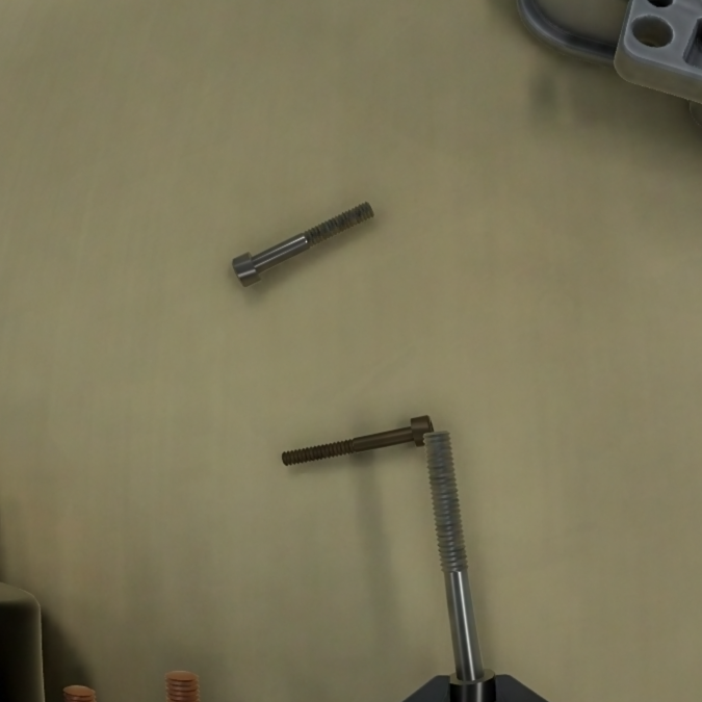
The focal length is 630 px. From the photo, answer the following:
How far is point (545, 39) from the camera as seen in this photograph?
16.6cm

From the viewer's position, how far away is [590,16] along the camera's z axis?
153mm

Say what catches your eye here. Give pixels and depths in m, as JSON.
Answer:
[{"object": "thin dark brown bolt", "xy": [396, 435], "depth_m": 0.149}, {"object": "silver-grey bolt", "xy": [469, 673], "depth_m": 0.109}]

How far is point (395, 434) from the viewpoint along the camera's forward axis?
0.490 feet

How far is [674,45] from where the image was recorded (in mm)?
125

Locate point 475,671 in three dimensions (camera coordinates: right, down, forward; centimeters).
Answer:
(2.1, 6.1, 10.9)

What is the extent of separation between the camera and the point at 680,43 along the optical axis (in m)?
0.124

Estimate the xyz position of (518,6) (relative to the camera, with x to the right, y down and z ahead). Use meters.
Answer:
(0.050, -0.107, 0.171)

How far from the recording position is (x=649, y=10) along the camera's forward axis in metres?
0.128

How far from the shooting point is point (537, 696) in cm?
8.9

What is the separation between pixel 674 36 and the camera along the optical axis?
0.411 ft
